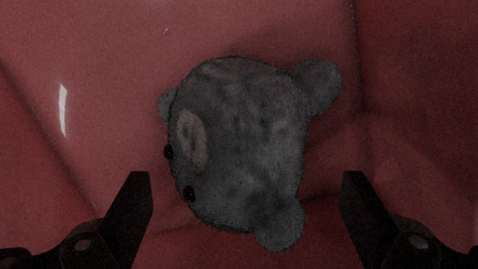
The point at 213,266 lies roughly 0.098 m from the fingertips.
Centering the claw on the point at 72,65 means moving it 0.110 m to the left and 0.040 m up.
Distance from the claw tips to the point at 22,116 is estimated at 0.161 m.
The approach depth from the fingertips to the point at 72,65 is about 0.066 m.
